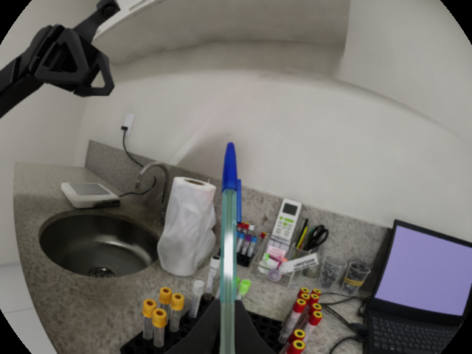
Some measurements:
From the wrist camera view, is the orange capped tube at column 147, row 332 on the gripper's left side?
Yes.
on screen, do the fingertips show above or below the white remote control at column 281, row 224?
The fingertips appear below the white remote control at column 281, row 224 in the 2D image.
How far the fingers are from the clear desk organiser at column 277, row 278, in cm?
Measured at the fingertips, my distance to the clear desk organiser at column 277, row 278 is 38.5 cm.
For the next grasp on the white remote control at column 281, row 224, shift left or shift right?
To center on the white remote control at column 281, row 224, the arm must translate right.
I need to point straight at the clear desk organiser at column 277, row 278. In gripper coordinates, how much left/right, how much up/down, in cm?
The in-plane displacement from the gripper axis to the clear desk organiser at column 277, row 278 amounts to 10.6 cm to the right and 23.0 cm down.
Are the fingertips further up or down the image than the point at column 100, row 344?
In the image, the fingertips appear further up.
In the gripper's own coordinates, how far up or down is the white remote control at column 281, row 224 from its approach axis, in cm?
The up/down move of the end effector in its own frame that lines it up with the white remote control at column 281, row 224 is 12.4 cm down.
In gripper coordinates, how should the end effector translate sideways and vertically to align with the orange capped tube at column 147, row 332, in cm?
In gripper coordinates, pointing the fingers straight at the orange capped tube at column 147, row 332 calls for a shift of 10.4 cm to the left and 13.4 cm down.
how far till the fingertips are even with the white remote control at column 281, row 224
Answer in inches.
The along-axis distance from the fingertips to the white remote control at column 281, row 224 works out to 15.2 in.
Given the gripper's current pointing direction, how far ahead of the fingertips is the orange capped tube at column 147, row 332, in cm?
The orange capped tube at column 147, row 332 lies ahead of the gripper tips, along the gripper axis, by 5.4 cm.
